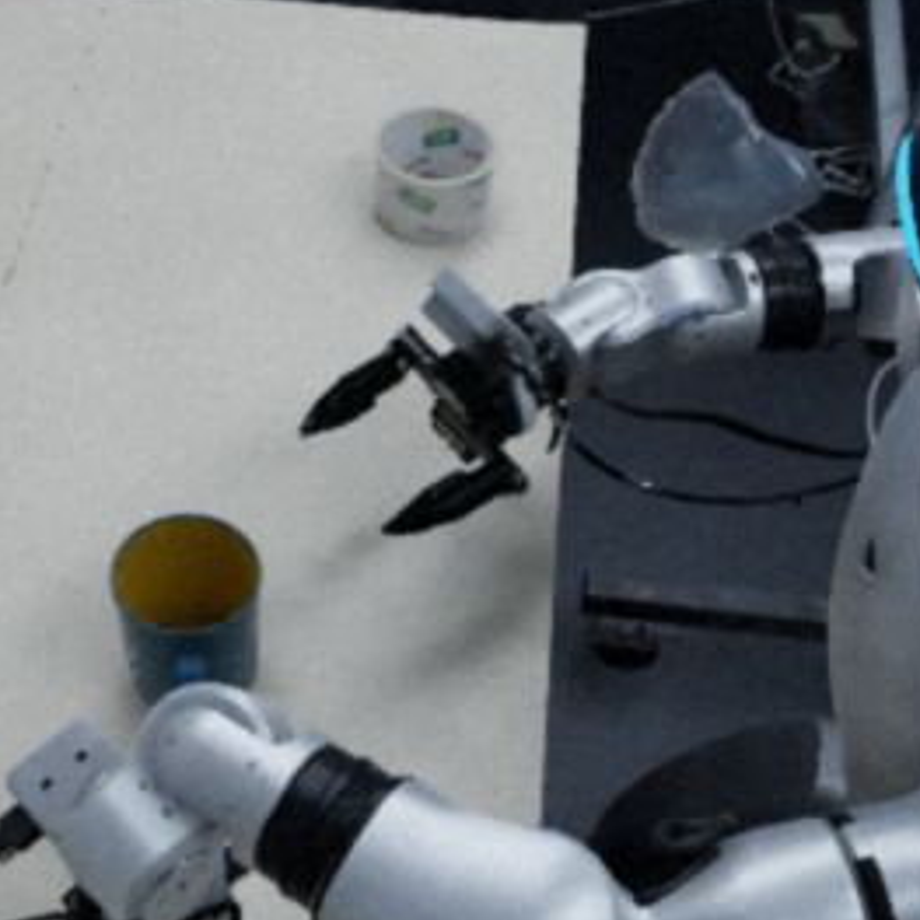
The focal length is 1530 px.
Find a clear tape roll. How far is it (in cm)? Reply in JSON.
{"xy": [435, 211], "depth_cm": 108.5}
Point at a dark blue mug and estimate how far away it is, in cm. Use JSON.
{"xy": [176, 617], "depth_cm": 91.4}
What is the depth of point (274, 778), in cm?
57.4
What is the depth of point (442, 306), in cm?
81.6
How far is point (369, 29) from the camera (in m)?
1.259
